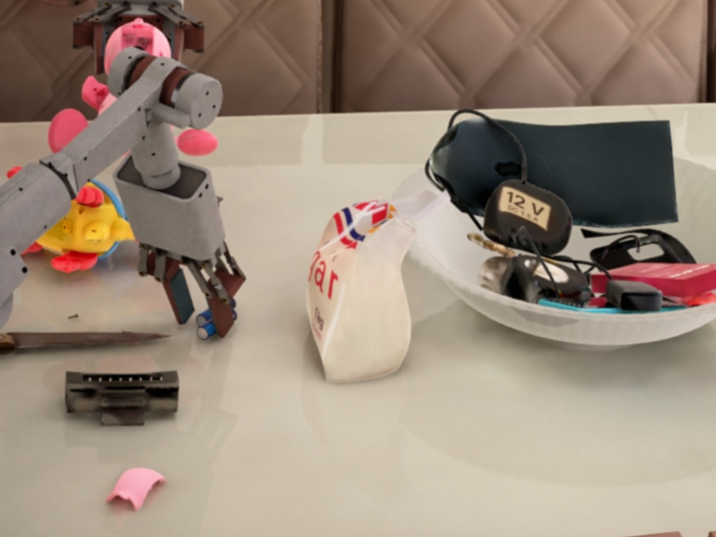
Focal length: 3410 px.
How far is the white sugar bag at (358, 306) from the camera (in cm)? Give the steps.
Actual size: about 17.4 cm
Endpoints: (337, 381), (389, 201)
Size in the image = sqrt((389 - 337)^2 + (381 - 201)^2) = 187 px
Distance = focal length * actual size / size in the image = 3410 * 17.4 / 187 = 317.3 cm
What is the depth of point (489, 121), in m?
3.38
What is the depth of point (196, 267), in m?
3.09
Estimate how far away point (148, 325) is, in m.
3.18
